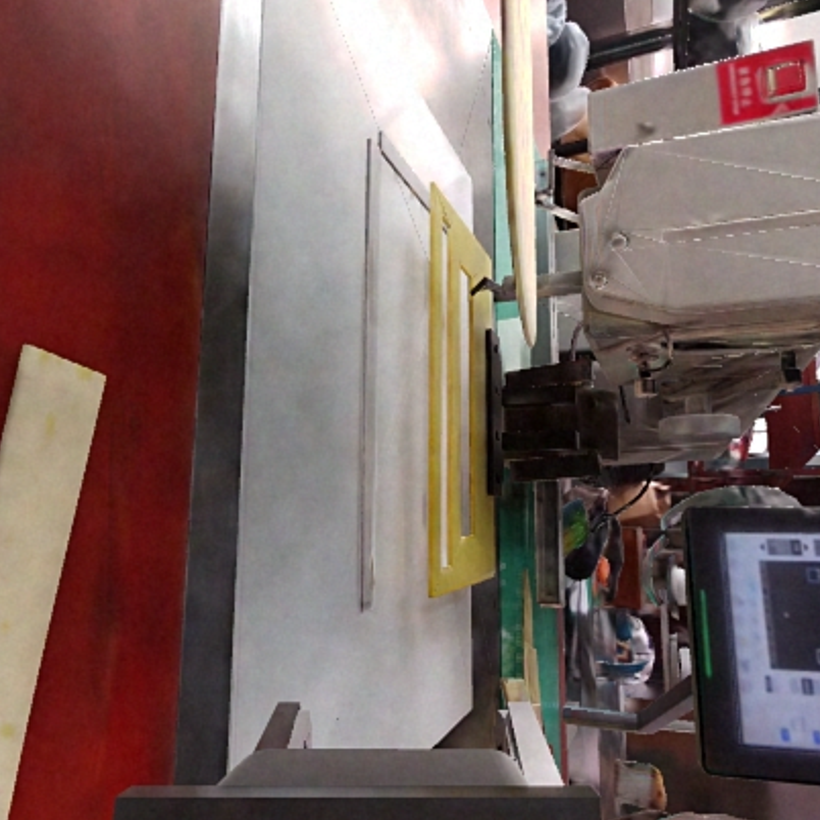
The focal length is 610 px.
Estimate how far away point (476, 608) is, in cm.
50.6
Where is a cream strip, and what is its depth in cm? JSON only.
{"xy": [31, 435], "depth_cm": 15.9}
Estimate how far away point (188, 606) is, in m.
0.210
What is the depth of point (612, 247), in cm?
36.8
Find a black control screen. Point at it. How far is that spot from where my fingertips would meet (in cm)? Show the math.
Where the fingertips would meet: pixel (404, 741), depth ≈ 12.1 cm
Black control screen: pixel (757, 570), depth ≈ 49.2 cm
Forward = object depth − fingertip depth = 49.2 − 12.1 = 37.1 cm
Right of the fingertips ≈ 27.4 cm
Down from the fingertips ≈ 5.7 cm
Distance = √(forward² + right² + down²) = √(37.1² + 27.4² + 5.7²) = 46.5 cm
